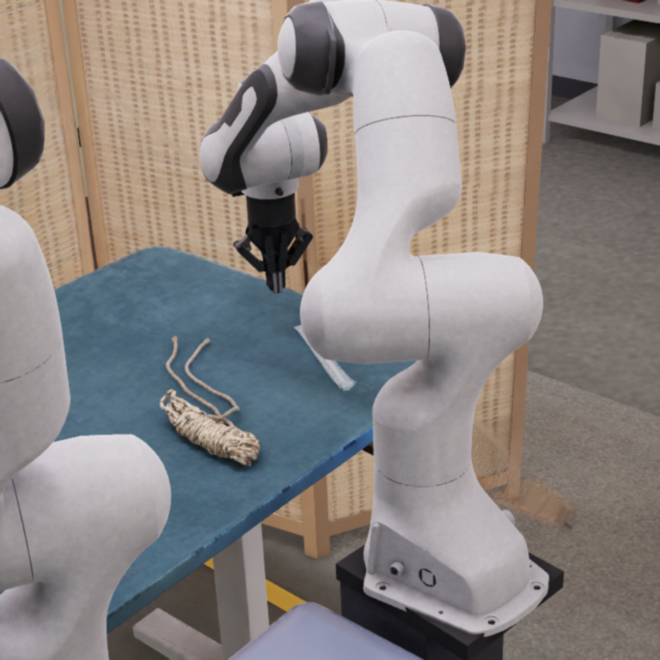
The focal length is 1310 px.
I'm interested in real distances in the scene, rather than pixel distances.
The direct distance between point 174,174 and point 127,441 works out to 1.44 metres.
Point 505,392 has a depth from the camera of 2.77 metres.
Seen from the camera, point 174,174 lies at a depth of 2.49 metres.
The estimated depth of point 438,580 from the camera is 1.46 metres.
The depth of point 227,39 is 2.30 metres.
